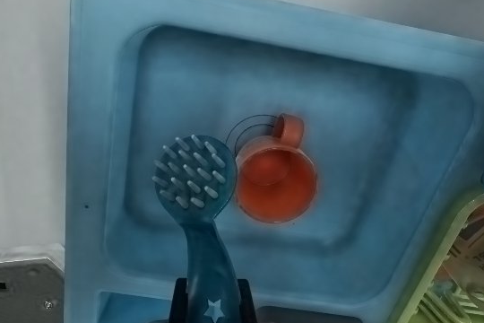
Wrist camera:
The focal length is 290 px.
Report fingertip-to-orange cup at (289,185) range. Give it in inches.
It's 4.1 inches.

